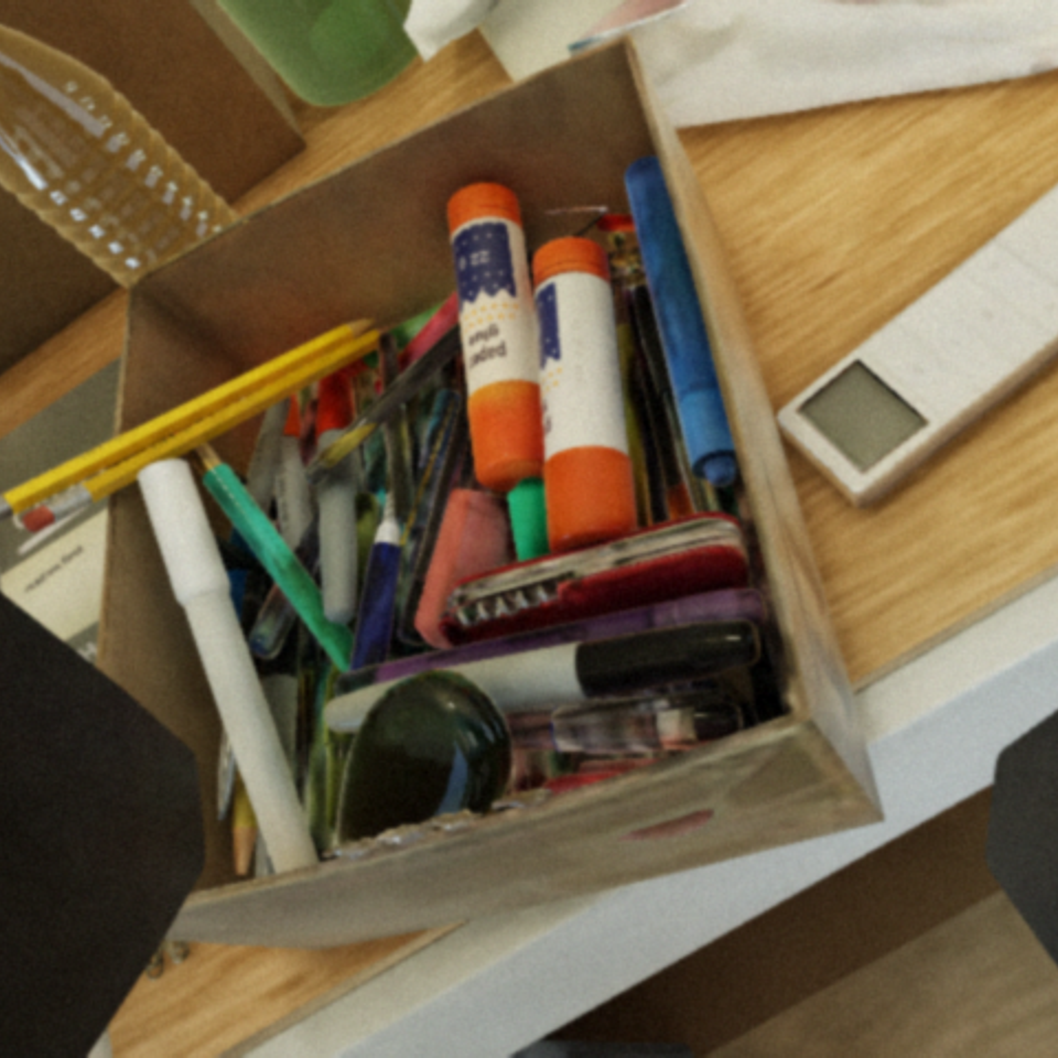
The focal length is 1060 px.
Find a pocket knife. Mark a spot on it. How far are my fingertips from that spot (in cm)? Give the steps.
Where the fingertips would meet: pixel (595, 802), depth ≈ 9.8 cm
Pocket knife: pixel (657, 571), depth ≈ 28.9 cm
Ahead = object depth − fingertip depth = 28.9 − 9.8 = 19.1 cm
Right of the fingertips ≈ 2.4 cm
Down from the fingertips ≈ -1.4 cm
Total distance = √(ahead² + right² + down²) = √(19.1² + 2.4² + (-1.4)²) = 19.3 cm
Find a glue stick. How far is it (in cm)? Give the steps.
Position in the image: (501, 327)
Edges: (456, 290), (530, 282)
Apparent size = √((530 − 456)² + (290 − 282)²) = 74 px
Real size ≈ 2.5 cm
Depth = focal length × real size ÷ apparent size = 1060 × 2.5 ÷ 74 = 35.8 cm
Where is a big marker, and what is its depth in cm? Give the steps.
Position in the image: (607, 673)
Edges: (599, 639), (610, 696)
Apparent size = √((610 − 599)² + (696 − 639)²) = 58 px
Real size ≈ 1.5 cm
Depth = focal length × real size ÷ apparent size = 1060 × 1.5 ÷ 58 = 27.4 cm
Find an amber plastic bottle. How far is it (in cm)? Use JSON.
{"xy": [1, 102], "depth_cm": 38.0}
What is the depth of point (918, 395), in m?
0.337
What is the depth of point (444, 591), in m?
0.331
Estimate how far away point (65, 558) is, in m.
0.482
